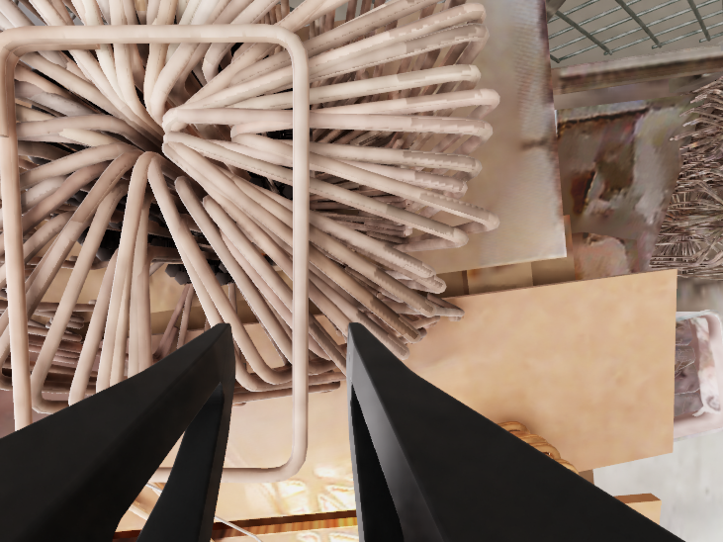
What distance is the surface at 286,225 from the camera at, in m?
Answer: 0.152
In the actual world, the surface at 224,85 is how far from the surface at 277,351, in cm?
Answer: 22.1
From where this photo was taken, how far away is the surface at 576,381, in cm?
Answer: 36.0
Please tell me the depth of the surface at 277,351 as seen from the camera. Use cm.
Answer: 33.3
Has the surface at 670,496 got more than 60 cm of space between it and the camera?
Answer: Yes.
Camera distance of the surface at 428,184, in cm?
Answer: 16.1
